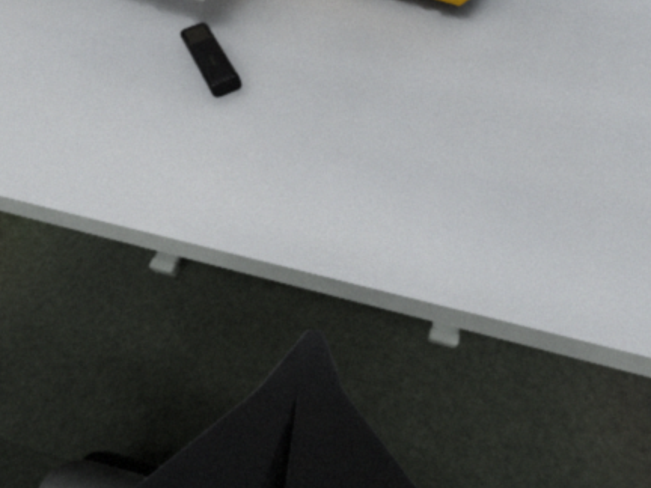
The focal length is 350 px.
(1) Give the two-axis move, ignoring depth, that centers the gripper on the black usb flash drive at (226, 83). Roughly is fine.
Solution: 6 cm left, then 6 cm up.
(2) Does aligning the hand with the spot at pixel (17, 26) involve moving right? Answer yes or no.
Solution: No.
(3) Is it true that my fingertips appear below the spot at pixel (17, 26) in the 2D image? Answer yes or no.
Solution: Yes.
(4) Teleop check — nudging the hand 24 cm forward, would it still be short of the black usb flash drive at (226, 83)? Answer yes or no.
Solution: No.
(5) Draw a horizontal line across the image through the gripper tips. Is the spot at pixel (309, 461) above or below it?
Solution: Below.
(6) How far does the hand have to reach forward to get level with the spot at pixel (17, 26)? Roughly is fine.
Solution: About 22 cm.
